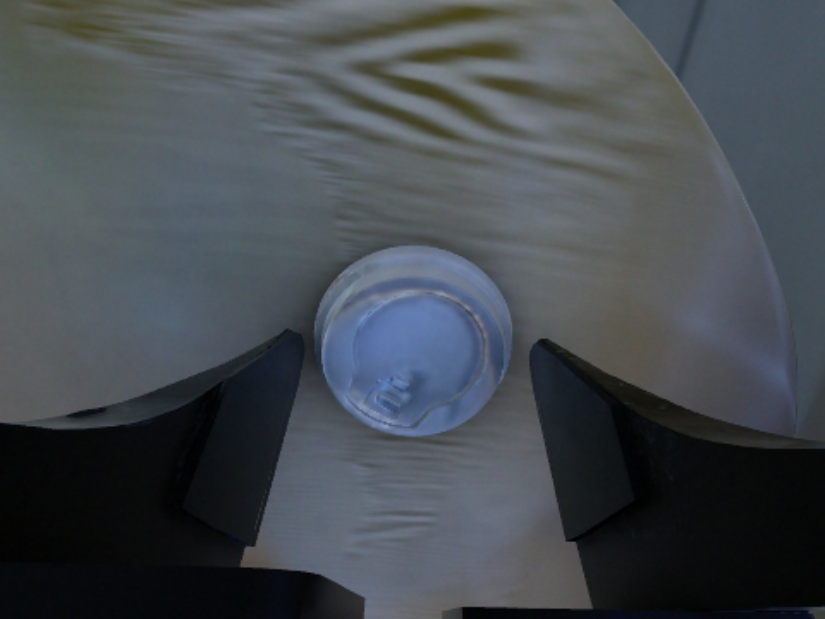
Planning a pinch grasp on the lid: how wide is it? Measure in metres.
0.077 m
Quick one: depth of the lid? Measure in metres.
0.146 m
